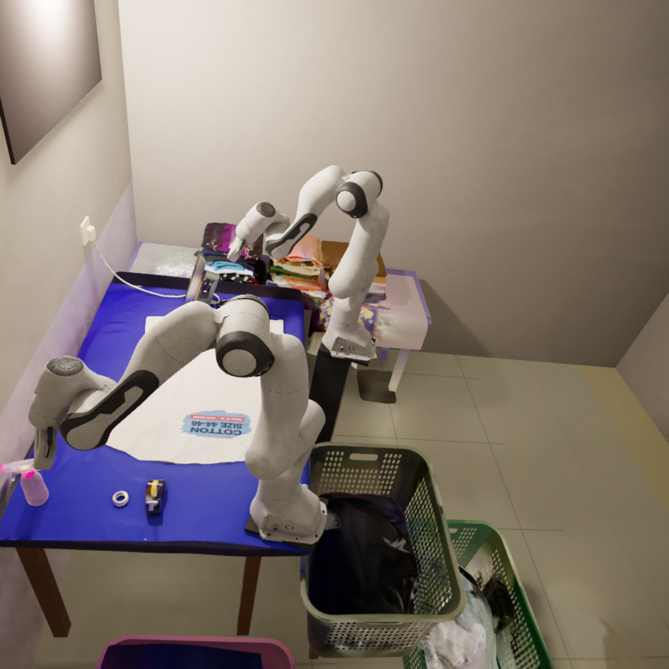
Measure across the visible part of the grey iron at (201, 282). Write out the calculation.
Physical span ~ 11.3 cm
Opposite edges: (190, 279), (216, 286)
Span in the image = sqrt((216 - 190)**2 + (286 - 279)**2) = 27 px
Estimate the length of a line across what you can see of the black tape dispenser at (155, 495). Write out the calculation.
Physical span ~ 9.6 cm
Opposite edges: (154, 515), (156, 479)
Span in the image = sqrt((156 - 154)**2 + (515 - 479)**2) = 36 px
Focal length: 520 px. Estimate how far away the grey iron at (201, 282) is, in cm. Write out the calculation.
Depth = focal length * physical span / span in the image = 520 * 11.3 / 27 = 217.6 cm
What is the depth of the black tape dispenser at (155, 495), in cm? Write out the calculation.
Depth = focal length * physical span / span in the image = 520 * 9.6 / 36 = 138.7 cm
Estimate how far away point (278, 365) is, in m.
1.107
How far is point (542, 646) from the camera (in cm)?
178.0
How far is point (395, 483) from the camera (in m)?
1.931
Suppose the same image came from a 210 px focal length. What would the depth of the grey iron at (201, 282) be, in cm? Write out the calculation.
Depth = focal length * physical span / span in the image = 210 * 11.3 / 27 = 87.9 cm
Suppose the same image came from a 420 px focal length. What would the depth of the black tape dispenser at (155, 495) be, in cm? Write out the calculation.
Depth = focal length * physical span / span in the image = 420 * 9.6 / 36 = 112.0 cm
